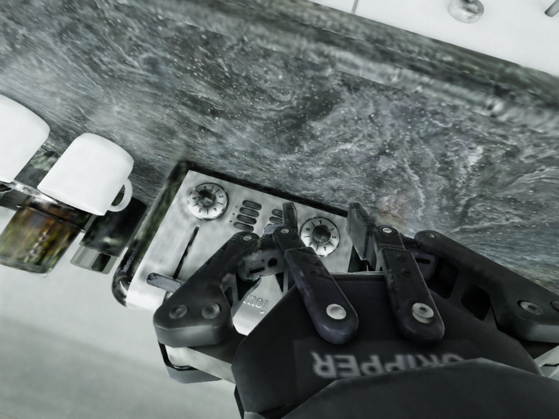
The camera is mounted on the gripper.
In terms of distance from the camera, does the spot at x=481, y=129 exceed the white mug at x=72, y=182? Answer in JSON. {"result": false}
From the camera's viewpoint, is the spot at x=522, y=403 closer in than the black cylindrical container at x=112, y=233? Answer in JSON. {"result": true}
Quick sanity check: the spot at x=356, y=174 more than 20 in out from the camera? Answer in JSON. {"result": false}
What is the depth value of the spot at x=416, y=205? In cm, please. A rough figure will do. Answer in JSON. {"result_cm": 26}
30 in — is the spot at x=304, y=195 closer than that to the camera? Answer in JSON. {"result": true}
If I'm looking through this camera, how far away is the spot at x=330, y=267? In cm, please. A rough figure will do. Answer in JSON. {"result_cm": 28}
